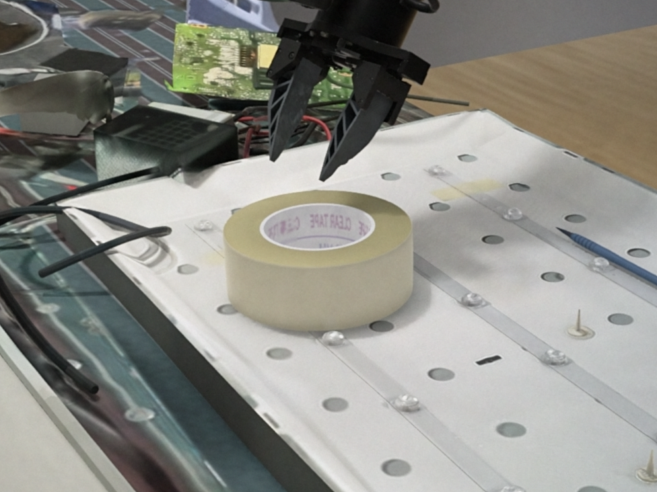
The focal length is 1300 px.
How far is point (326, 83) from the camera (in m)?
1.353
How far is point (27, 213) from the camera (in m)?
1.030
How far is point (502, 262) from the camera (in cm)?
96.3
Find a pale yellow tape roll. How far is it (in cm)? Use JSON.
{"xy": [286, 247], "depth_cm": 88.3}
